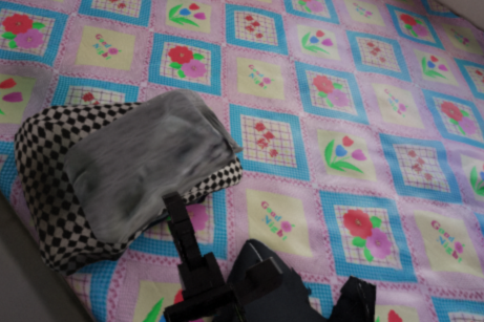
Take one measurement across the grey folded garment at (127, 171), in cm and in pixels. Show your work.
True size ≈ 31.4 cm
Edges: (81, 206), (210, 110)
Apparent size = √((210 − 81)² + (206 − 110)²) = 161 px
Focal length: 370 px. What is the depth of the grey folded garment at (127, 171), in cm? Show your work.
Depth = focal length × true size / apparent size = 370 × 31.4 / 161 = 72.2 cm
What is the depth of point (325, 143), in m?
1.071
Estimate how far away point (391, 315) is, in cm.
81.4
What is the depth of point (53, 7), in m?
1.125
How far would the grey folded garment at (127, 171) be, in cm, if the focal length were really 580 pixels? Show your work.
Depth = focal length × true size / apparent size = 580 × 31.4 / 161 = 113.1 cm
